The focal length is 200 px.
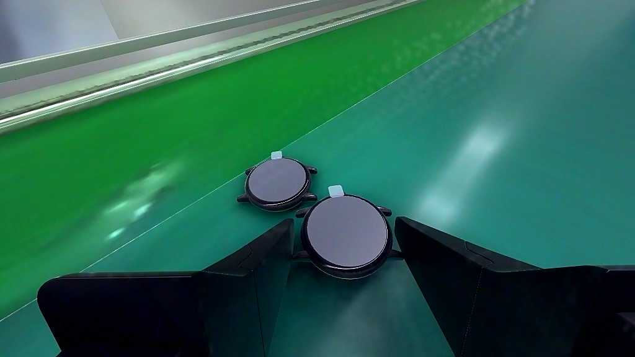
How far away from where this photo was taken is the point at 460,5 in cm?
57.5

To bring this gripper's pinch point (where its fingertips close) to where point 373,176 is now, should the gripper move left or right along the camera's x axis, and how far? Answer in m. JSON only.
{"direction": "right", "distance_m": 0.030}

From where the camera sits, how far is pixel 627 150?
0.165 m

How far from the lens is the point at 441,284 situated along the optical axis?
72 millimetres

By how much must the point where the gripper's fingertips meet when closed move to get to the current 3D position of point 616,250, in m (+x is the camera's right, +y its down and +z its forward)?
(0.155, 0.014, 0.005)

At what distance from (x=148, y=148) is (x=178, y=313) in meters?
0.218

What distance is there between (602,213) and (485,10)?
664 millimetres

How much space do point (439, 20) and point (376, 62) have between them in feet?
1.014

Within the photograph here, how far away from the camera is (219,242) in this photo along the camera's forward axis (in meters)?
0.123

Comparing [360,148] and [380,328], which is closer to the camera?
[380,328]

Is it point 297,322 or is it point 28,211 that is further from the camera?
point 28,211

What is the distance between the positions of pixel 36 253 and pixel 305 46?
0.415m

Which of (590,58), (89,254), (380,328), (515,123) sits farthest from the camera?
(590,58)

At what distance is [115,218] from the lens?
146 millimetres

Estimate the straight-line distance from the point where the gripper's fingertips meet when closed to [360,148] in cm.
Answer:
8.8

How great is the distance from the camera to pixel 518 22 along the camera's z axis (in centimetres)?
41.7

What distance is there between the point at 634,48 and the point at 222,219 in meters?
0.618

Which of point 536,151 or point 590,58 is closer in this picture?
point 536,151

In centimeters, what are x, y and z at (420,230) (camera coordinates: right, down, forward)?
(4.3, 2.2, 8.4)

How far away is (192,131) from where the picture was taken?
0.212 m

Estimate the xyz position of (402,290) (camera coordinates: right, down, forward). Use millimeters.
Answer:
(44, 57, 103)

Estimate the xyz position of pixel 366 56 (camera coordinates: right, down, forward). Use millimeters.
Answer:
(81, -203, 337)

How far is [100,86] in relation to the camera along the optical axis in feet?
0.879

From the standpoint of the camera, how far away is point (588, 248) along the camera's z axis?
11.5cm

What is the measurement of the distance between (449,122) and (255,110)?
206 mm

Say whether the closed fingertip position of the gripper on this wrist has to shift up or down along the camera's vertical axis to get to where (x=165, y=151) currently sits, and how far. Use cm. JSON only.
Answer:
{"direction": "up", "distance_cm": 5.2}

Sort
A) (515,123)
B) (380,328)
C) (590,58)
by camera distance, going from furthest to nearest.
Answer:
(590,58) → (515,123) → (380,328)
